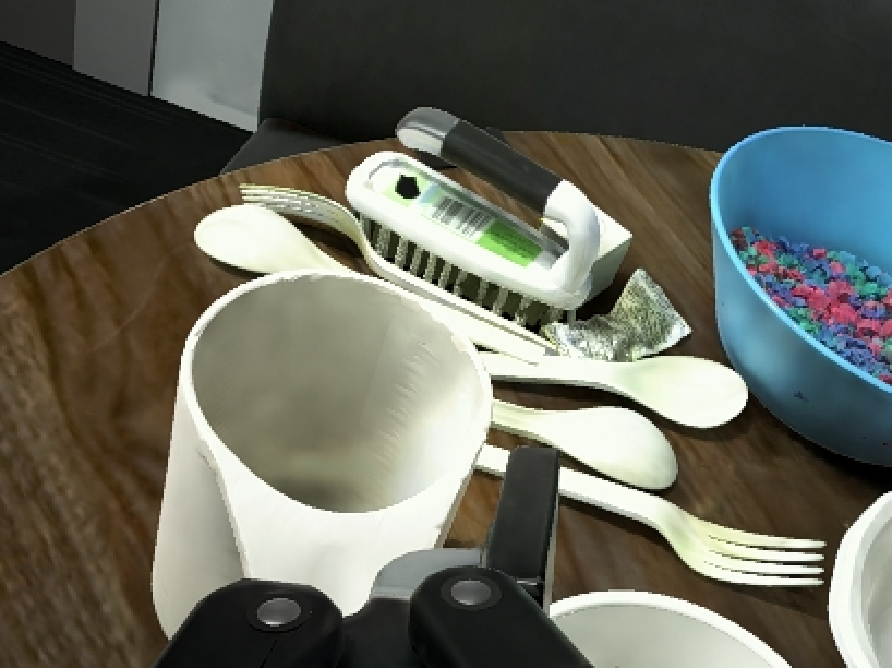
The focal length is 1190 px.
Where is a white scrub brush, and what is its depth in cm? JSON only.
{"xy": [428, 221], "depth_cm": 47.2}
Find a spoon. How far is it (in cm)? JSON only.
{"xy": [635, 446], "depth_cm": 44.2}
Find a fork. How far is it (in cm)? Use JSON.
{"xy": [323, 210], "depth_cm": 48.4}
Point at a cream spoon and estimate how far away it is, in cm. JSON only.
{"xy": [280, 245], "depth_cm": 46.6}
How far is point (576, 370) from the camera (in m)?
0.464
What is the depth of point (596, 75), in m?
1.548
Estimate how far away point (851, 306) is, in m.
0.536
